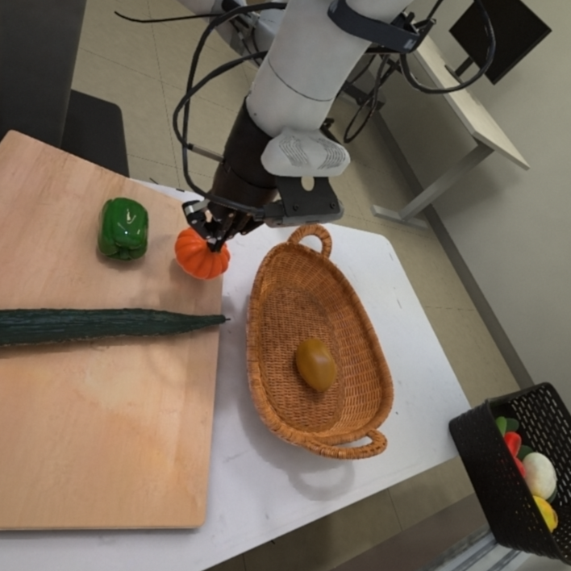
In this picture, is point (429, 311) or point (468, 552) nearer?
point (468, 552)

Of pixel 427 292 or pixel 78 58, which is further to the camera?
pixel 427 292

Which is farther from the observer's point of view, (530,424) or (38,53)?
(530,424)

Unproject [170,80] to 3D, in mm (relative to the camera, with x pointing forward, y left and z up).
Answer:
(1886, 594, 1060)

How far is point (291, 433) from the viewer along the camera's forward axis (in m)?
0.48

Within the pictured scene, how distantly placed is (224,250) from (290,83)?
297 millimetres

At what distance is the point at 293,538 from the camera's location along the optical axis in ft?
3.38

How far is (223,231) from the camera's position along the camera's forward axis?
484 mm

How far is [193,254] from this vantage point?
20.67 inches

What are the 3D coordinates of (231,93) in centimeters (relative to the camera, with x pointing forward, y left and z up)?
(218.1, 32.1, 114.8)

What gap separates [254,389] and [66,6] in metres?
0.80

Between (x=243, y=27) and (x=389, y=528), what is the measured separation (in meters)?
1.46

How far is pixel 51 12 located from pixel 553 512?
1.33 meters

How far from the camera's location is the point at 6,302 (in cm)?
42.0

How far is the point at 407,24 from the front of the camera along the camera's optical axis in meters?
0.29

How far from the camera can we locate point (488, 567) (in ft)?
2.20

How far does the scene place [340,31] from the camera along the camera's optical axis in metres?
0.26
